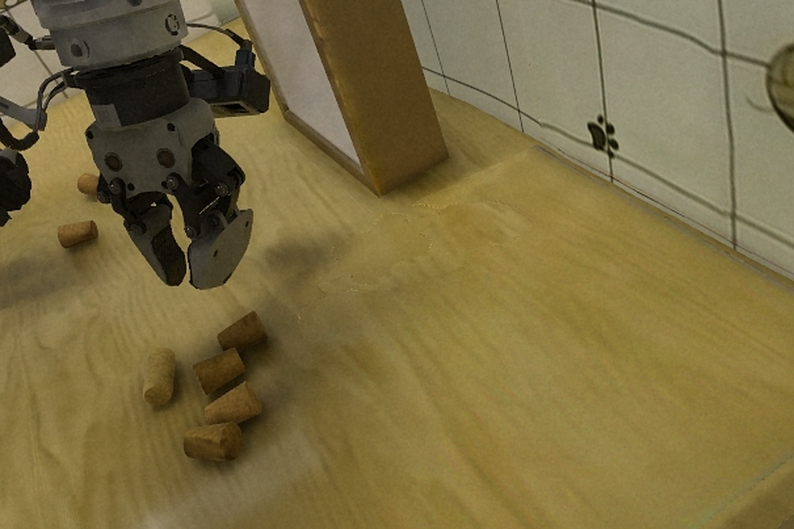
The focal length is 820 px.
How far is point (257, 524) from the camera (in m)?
0.458
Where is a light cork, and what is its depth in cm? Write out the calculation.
Position in the image: (159, 393)
Opposite edges: (156, 405), (161, 346)
Apparent size = √((161 − 156)² + (405 − 346)²) = 59 px
Real size ≈ 4.2 cm
Distance = focal length × real size ÷ apparent size = 820 × 4.2 ÷ 59 = 58.4 cm
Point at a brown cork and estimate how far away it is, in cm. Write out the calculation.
Position in the image: (222, 362)
Opposite edges: (198, 380), (241, 359)
Apparent size = √((241 − 198)² + (380 − 359)²) = 48 px
Real size ≈ 3.0 cm
Distance = focal length × real size ÷ apparent size = 820 × 3.0 ÷ 48 = 51.2 cm
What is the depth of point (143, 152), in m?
0.492
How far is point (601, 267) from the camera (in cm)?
55.3
